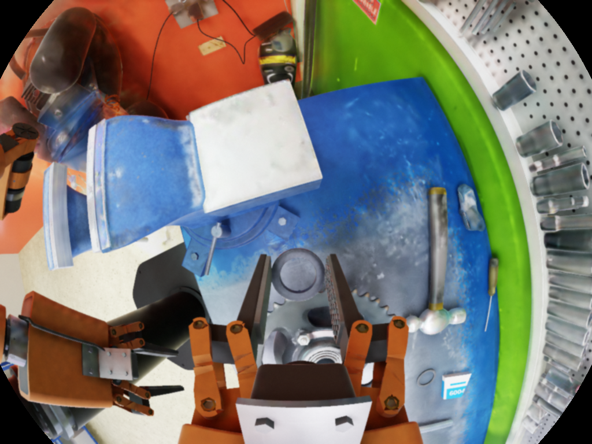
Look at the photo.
Where along the depth axis is the blue bench vise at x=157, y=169, counting from the camera?
A. 16.0cm
B. 34.9cm
A.
In camera terms, does the TCP go up or down to point at the socket at x=513, y=89?
A. down
B. up
B.
Approach-axis distance from fingertips to the socket at x=513, y=89, please.
A. 6.3cm
B. 3.2cm
C. 1.7cm
D. 12.1cm
B.
Gripper-to-blue bench vise alignment offset, please.
A. right 11.6cm; down 7.2cm
B. right 11.6cm; up 7.2cm
C. left 11.6cm; up 7.2cm
D. left 11.6cm; down 7.2cm
C.
Compared with the jaws, is the hammer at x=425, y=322 on the left or the right?
A. right
B. left
A.
